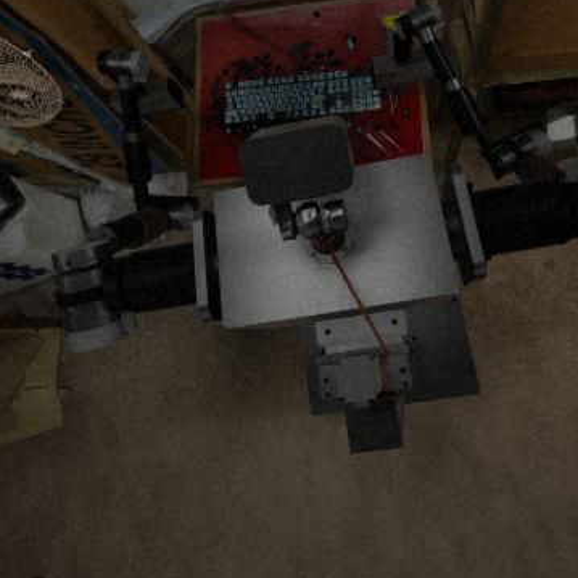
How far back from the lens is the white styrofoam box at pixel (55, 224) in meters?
Measured from the camera, the white styrofoam box at pixel (55, 224) is 2.10 meters away.
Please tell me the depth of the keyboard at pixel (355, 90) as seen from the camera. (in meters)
The keyboard at pixel (355, 90) appears at a camera distance of 1.26 meters.
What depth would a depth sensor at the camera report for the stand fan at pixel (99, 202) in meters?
The stand fan at pixel (99, 202) sits 2.27 meters from the camera.
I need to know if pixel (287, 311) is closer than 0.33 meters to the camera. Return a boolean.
False
